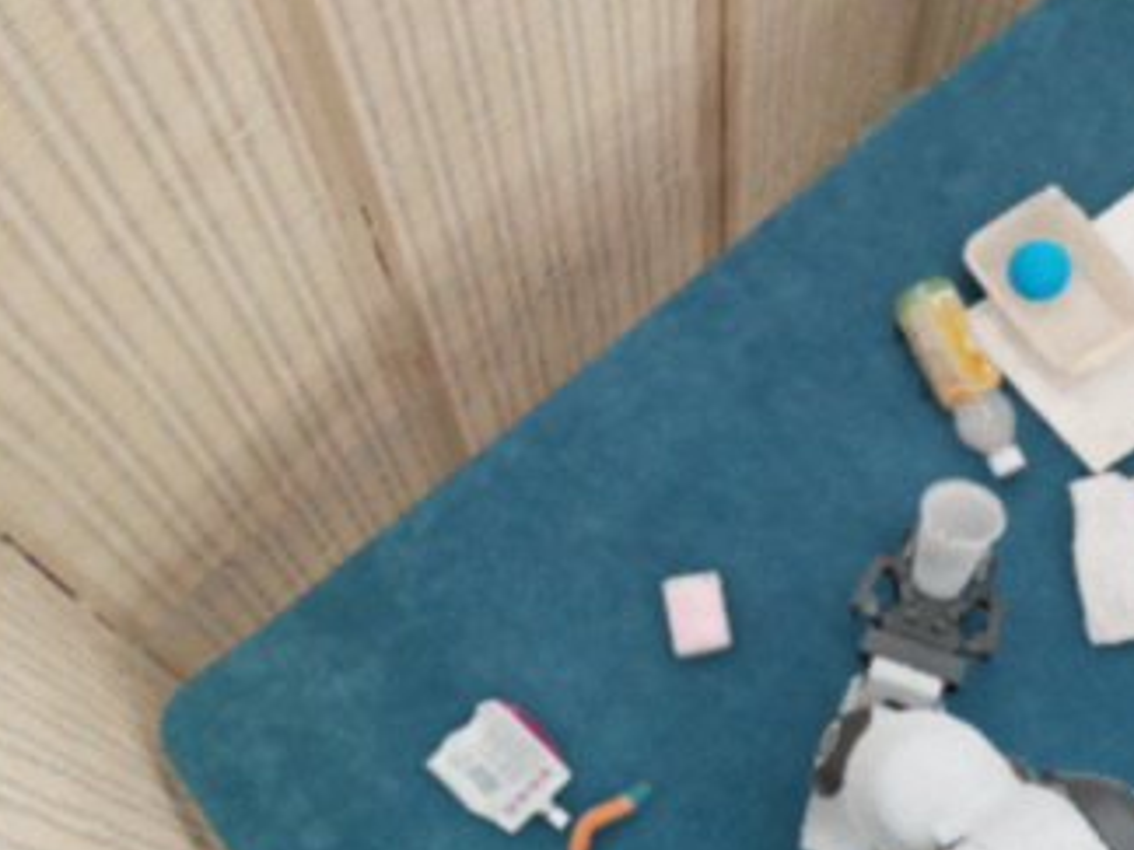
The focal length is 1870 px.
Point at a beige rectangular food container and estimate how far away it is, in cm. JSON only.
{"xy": [1065, 327], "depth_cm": 191.8}
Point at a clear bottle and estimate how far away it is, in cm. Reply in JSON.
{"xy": [967, 376], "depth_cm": 186.5}
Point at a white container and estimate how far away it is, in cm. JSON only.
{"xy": [960, 533], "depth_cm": 179.7}
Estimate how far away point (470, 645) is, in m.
1.916
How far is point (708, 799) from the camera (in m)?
1.830
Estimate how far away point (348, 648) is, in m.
1.935
